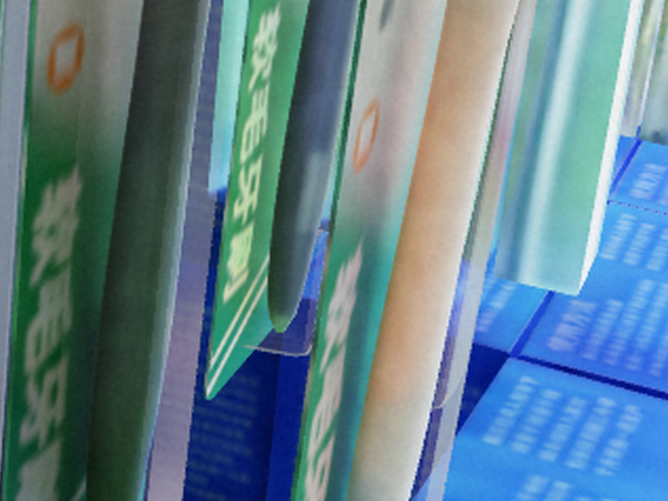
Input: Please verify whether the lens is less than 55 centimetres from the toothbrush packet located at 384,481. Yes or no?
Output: yes
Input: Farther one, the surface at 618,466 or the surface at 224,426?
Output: the surface at 224,426
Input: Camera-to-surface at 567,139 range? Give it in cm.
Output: 37.5 centimetres
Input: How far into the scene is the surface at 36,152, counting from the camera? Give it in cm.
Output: 22.3 centimetres
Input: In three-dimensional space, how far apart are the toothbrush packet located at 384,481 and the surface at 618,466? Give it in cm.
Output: 21.9 centimetres
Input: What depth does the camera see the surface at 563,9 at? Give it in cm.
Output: 36.4 centimetres
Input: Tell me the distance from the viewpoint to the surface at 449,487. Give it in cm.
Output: 42.7 centimetres
